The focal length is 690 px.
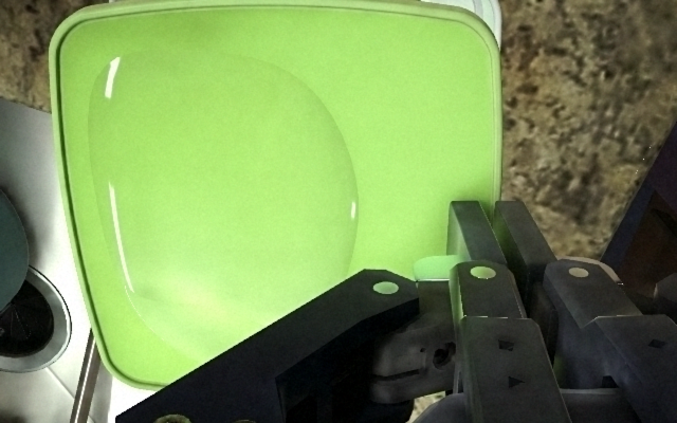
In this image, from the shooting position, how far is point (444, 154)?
163 millimetres

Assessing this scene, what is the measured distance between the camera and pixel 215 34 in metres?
0.154

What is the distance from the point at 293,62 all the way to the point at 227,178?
0.032m

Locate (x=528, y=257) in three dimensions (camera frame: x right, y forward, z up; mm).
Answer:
(38, 138, -9)

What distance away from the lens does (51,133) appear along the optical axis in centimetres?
50.0

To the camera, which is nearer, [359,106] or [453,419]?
[453,419]

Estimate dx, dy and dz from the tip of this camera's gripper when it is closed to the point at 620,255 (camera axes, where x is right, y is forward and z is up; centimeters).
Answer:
(45.8, 103.1, -7.1)

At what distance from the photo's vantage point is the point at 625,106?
30.8 cm

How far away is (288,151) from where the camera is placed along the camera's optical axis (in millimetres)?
163

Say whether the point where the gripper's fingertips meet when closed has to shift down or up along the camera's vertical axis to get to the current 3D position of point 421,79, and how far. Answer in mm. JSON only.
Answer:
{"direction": "up", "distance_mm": 36}

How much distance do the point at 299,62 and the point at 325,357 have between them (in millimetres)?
76

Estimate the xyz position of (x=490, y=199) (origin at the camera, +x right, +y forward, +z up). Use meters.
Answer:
(0.037, 0.168, 0.003)

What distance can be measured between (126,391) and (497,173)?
519 mm

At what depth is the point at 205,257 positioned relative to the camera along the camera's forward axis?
17.5 centimetres

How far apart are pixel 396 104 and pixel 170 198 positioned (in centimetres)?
5.9

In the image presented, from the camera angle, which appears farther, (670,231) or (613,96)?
(670,231)

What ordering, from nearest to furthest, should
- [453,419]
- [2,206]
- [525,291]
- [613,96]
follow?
[453,419], [525,291], [613,96], [2,206]

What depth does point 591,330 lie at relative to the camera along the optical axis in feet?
0.345

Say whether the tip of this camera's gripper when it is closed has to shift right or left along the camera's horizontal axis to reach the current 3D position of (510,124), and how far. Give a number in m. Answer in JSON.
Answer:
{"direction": "right", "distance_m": 0.042}

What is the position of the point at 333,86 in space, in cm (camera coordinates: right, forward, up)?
(-0.1, 15.8, 2.9)

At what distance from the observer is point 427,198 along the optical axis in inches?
6.62

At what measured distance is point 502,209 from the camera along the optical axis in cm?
16.0

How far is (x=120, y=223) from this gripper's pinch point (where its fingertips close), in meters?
0.091

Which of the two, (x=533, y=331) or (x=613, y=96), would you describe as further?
(x=613, y=96)

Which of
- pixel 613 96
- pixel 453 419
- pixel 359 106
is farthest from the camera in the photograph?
pixel 613 96

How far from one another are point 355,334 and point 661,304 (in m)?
0.054

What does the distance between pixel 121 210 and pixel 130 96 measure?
30mm
